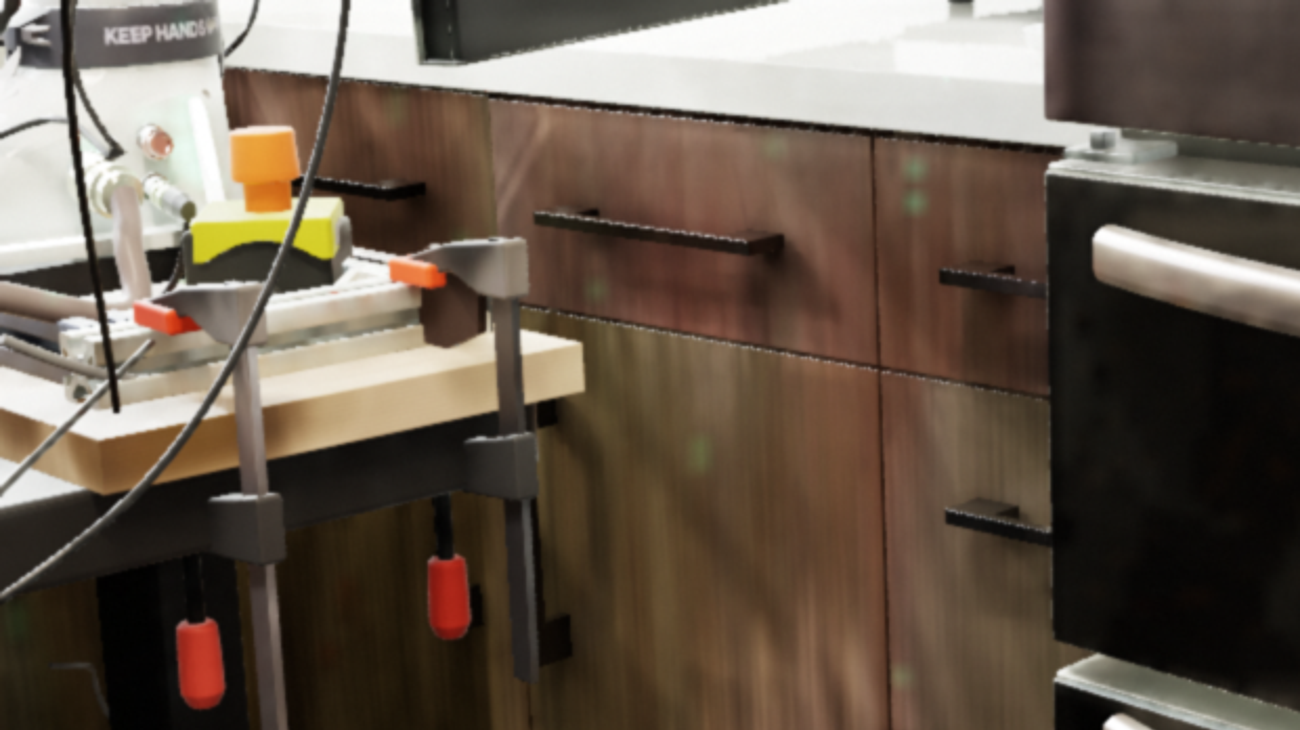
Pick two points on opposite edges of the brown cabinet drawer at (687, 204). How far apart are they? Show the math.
Actual size ~ 15.7 cm
Edge pixels: (675, 329), (696, 113)
Size in pixels = sqrt((696 - 675)**2 + (329 - 113)**2) = 217 px
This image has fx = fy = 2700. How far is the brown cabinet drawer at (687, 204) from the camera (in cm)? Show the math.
Depth = focal length * actual size / size in pixels = 2700 * 15.7 / 217 = 195.3 cm
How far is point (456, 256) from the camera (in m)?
1.516
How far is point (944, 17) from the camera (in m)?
2.008
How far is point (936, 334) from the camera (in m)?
1.738
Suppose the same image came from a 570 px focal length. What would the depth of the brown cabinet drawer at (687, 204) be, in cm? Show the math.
Depth = focal length * actual size / size in pixels = 570 * 15.7 / 217 = 41.2 cm
